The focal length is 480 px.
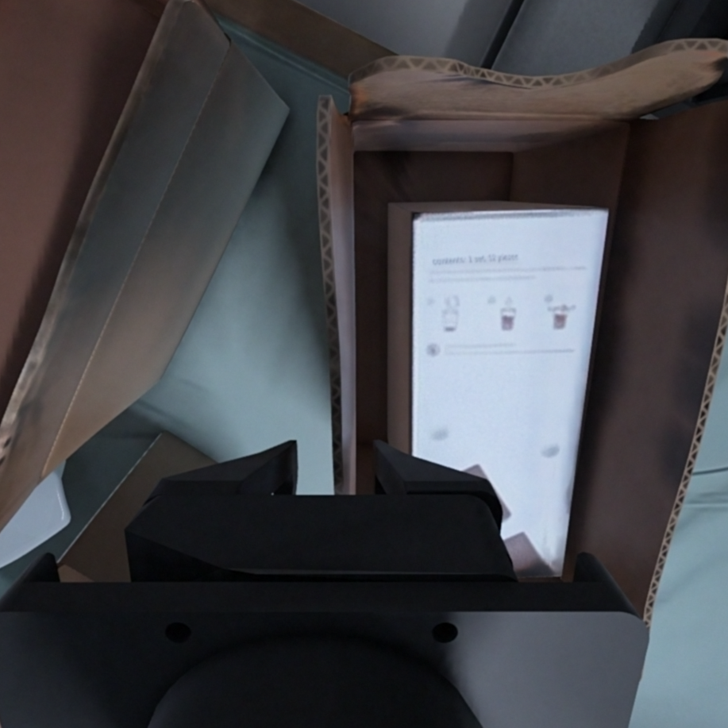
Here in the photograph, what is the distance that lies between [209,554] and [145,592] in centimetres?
1.4

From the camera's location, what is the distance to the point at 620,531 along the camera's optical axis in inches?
7.60

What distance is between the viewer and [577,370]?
197mm

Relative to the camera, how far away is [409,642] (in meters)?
0.074

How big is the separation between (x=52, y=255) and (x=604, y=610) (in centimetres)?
20.4

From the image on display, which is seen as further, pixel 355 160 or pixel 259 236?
pixel 259 236

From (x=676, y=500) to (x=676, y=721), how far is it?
49.2 centimetres

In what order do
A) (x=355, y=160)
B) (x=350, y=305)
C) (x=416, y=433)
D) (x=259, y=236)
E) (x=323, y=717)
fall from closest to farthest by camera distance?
1. (x=323, y=717)
2. (x=350, y=305)
3. (x=416, y=433)
4. (x=355, y=160)
5. (x=259, y=236)

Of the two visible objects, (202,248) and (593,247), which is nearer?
(593,247)

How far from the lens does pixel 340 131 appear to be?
0.156 meters

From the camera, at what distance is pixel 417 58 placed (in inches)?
4.51

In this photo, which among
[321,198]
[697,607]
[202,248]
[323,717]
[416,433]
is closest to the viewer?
[323,717]

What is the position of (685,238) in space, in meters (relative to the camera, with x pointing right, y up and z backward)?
(0.100, 0.039, -0.153)

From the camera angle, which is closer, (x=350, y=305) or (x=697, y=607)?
(x=350, y=305)

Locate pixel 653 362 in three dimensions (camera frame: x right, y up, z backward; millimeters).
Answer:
(101, 1, -171)

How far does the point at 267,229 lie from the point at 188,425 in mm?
160

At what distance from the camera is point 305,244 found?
32.0 cm

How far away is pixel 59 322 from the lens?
0.142 metres

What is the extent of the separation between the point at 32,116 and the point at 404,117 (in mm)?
131

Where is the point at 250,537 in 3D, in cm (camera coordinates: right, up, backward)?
(-2.1, -3.2, -9.0)

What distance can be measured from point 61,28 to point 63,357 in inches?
4.34

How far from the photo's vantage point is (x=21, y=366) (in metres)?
0.197

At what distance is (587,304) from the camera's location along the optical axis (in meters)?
0.188
